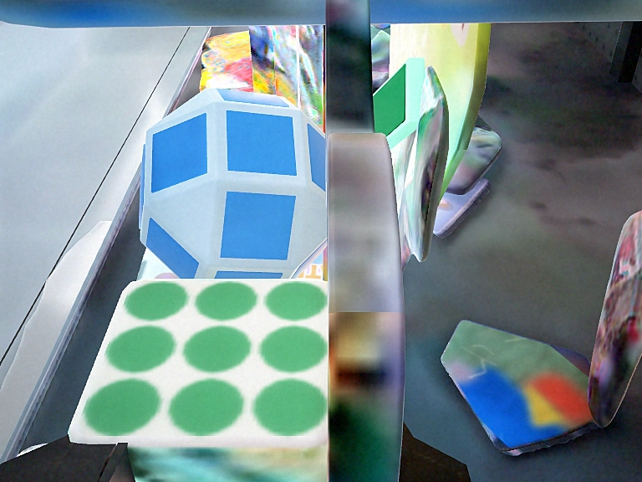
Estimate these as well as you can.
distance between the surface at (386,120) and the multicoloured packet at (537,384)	7.1 inches
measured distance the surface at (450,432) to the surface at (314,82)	11.1 inches
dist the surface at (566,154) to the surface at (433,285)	9.2 inches
